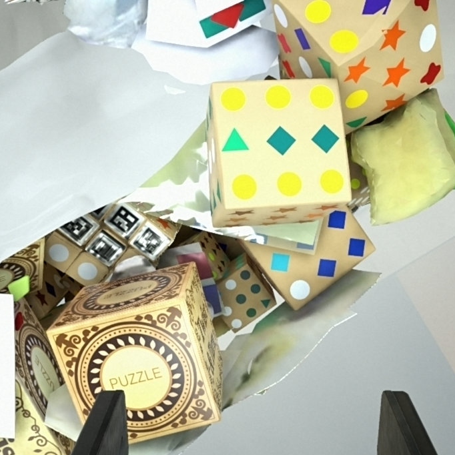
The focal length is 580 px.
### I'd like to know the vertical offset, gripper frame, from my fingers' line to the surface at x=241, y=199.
Estimate: 37 millimeters up.

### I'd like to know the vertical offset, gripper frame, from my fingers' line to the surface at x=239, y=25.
Estimate: 111 millimeters up.

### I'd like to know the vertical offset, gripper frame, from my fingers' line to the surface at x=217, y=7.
Estimate: 118 millimeters up.

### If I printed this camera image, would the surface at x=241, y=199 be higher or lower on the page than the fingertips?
The surface at x=241, y=199 is higher in the camera image.

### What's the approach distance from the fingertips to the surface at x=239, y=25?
Close to 179 millimeters.

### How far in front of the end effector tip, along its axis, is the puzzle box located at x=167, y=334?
Estimated 79 millimeters.

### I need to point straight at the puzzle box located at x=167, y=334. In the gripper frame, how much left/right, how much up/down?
Move the gripper 34 millimeters left and 14 millimeters down.

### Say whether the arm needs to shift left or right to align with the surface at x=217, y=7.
It's left for the surface at x=217, y=7.

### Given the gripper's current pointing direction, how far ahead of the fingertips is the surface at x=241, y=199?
102 millimeters more.

